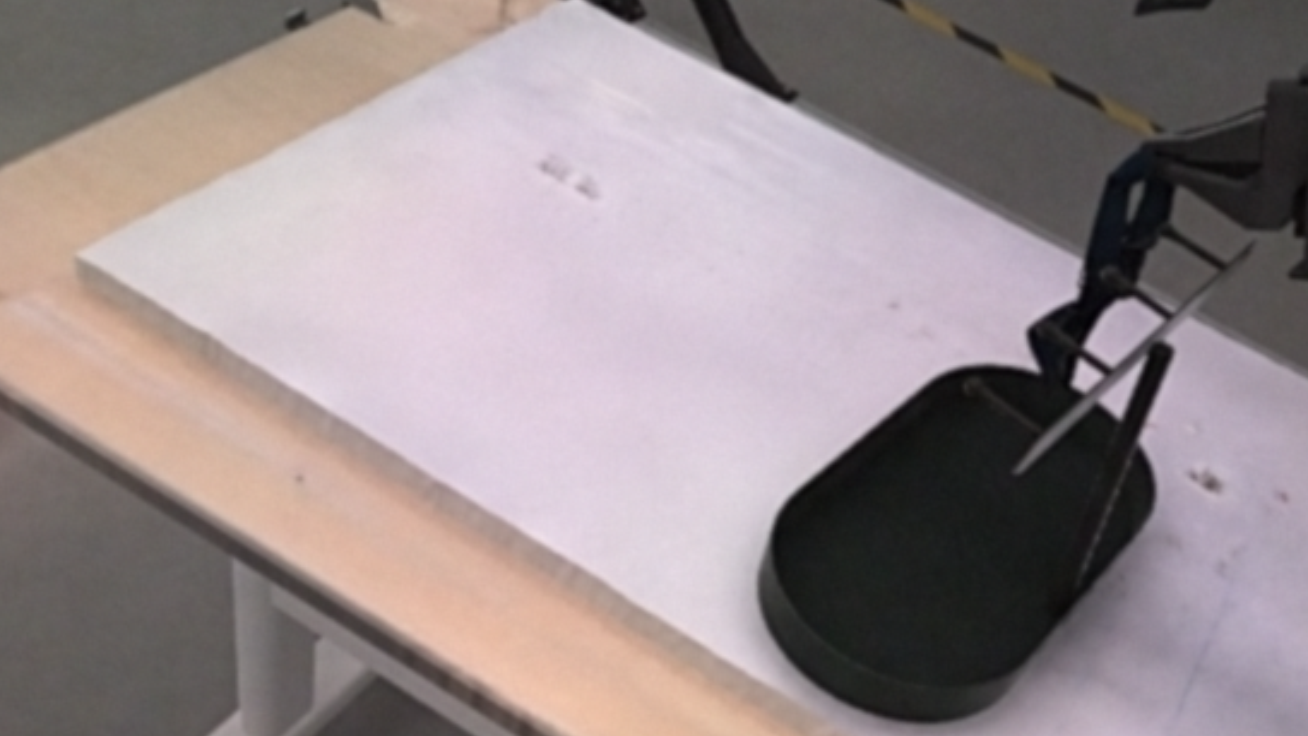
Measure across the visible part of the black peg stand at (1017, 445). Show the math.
Real size ≈ 15.8 cm
Opposite edges: (954, 368), (1116, 565)
Apparent size = √((1116 - 954)² + (565 - 368)²) = 255 px
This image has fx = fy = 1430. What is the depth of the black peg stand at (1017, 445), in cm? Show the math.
Depth = focal length · real size / apparent size = 1430 · 15.8 / 255 = 88.6 cm
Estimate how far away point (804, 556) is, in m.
0.79
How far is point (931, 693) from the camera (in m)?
0.71
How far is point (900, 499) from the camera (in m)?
0.84
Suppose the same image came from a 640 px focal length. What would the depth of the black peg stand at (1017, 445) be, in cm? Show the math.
Depth = focal length · real size / apparent size = 640 · 15.8 / 255 = 39.7 cm
